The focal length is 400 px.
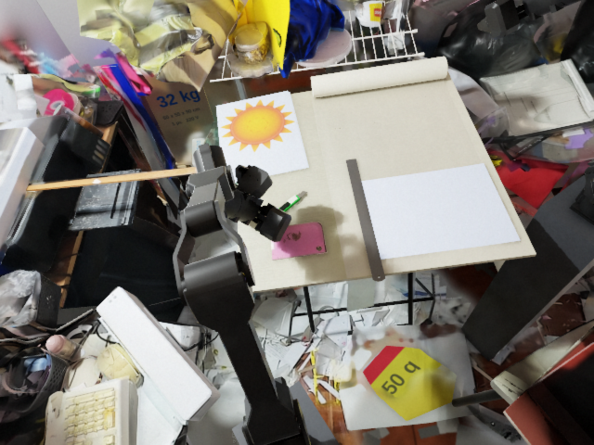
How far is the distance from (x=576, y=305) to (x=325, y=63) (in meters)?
1.319

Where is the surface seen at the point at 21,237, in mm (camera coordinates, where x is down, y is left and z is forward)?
(34, 603, 879)

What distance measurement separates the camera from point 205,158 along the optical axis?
72.5cm

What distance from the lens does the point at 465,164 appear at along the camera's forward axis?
0.951 m

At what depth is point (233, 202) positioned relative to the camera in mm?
732

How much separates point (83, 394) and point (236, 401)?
750mm

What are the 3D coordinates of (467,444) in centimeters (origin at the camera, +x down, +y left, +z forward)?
(73.6, -56.4, 132.9)

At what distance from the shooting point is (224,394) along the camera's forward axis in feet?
4.813

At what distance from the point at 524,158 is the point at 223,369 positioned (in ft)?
4.295

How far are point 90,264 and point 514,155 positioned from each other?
1.460m

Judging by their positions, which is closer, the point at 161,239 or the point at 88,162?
the point at 88,162

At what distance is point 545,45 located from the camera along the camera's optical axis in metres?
1.555

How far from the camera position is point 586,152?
1.360 meters

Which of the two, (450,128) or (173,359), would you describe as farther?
(450,128)

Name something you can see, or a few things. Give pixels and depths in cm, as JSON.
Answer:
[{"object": "red rectangular slab", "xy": [538, 422], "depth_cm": 89.0}, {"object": "white yellow packet", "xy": [404, 382], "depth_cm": 140.9}, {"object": "white laminator", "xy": [181, 374], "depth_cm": 80.2}, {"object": "white sheet", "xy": [469, 198], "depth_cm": 89.4}, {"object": "red flat sheet", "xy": [530, 187], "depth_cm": 135.7}]

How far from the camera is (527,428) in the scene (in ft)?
2.895

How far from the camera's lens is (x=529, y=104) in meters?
1.415

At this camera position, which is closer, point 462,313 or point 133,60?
point 133,60
